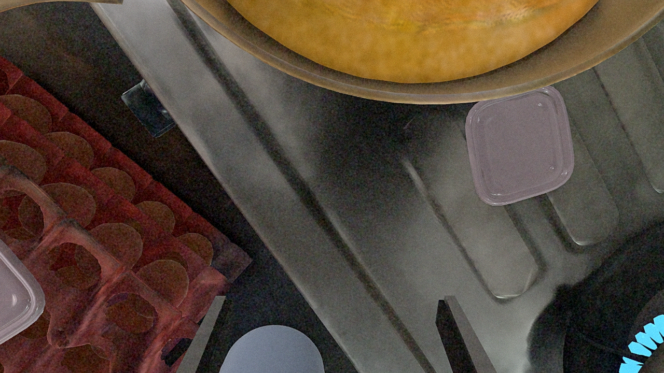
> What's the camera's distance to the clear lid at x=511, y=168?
269 mm
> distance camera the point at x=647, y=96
270 mm
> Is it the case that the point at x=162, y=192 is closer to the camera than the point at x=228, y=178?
No
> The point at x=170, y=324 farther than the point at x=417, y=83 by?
53 mm
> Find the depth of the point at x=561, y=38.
188 mm
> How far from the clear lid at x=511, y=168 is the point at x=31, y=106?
398 mm
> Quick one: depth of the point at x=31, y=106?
304 mm
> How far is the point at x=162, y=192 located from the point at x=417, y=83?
267 mm
